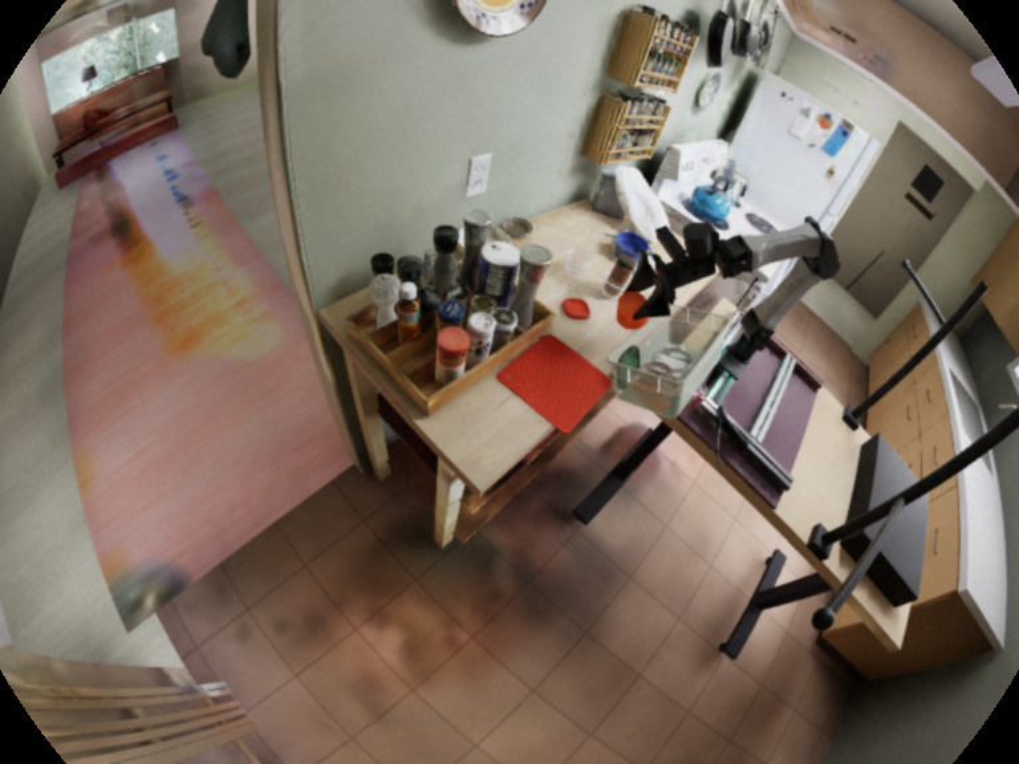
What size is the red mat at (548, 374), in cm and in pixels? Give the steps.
True span ≈ 18.6 cm
Edge pixels: (521, 352), (590, 409)
Apparent span = √((590 - 521)² + (409 - 352)²) = 89 px
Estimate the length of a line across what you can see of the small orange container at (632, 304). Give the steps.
True span ≈ 8.4 cm
Edge pixels: (632, 291), (632, 330)
Apparent span = 330 - 291 = 39 px
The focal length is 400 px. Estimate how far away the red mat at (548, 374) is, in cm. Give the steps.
Depth = focal length · true span / apparent span = 400 · 18.6 / 89 = 83.6 cm
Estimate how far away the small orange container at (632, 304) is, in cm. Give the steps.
Depth = focal length · true span / apparent span = 400 · 8.4 / 39 = 86.2 cm
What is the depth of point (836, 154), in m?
1.433
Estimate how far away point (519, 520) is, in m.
1.541
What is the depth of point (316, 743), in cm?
87.4
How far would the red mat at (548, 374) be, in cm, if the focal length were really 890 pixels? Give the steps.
Depth = focal length · true span / apparent span = 890 · 18.6 / 89 = 186.0 cm
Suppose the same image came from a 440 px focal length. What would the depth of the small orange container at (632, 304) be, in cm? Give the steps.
Depth = focal length · true span / apparent span = 440 · 8.4 / 39 = 94.8 cm
